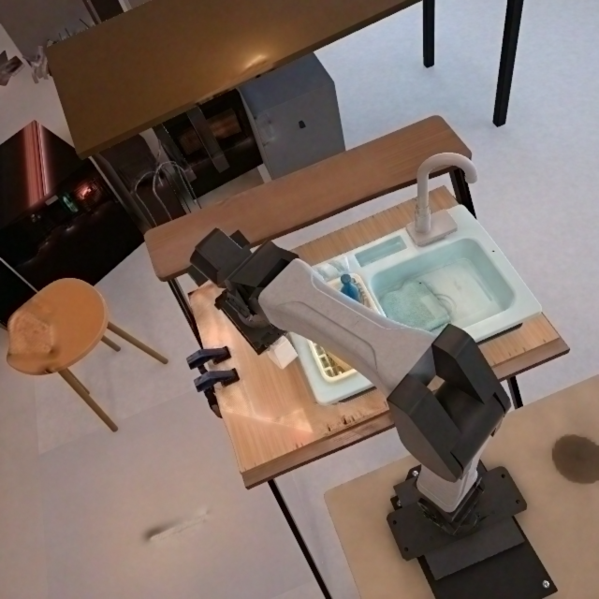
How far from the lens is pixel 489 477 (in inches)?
32.27

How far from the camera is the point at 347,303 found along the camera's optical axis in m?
0.517

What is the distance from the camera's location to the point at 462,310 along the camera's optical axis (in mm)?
949

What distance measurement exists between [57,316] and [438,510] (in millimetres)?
1252

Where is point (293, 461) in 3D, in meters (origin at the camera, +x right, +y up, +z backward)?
(-0.010, -0.273, -0.903)

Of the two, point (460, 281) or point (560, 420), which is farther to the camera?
point (460, 281)

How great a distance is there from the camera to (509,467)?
843 millimetres

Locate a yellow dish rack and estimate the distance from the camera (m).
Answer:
(312, 347), 0.894 m

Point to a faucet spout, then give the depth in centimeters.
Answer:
(458, 159), 82.2 centimeters

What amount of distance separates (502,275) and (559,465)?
31.2 centimetres

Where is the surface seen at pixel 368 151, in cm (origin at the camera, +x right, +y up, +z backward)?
(14.2, 30.5, -110.6)

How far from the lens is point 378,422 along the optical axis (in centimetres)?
91.0

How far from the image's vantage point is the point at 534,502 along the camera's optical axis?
0.811 metres

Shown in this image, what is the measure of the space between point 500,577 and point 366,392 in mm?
328

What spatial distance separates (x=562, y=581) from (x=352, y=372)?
16.20 inches

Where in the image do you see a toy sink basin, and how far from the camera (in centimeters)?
(487, 312), 93.8 centimeters

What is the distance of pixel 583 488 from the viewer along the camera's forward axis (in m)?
0.807

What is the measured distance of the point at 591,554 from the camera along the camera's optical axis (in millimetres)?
761

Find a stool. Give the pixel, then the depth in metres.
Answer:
(41,328), 1.551 metres

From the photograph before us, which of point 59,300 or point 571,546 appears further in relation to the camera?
point 59,300

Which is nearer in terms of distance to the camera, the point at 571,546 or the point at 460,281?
the point at 571,546
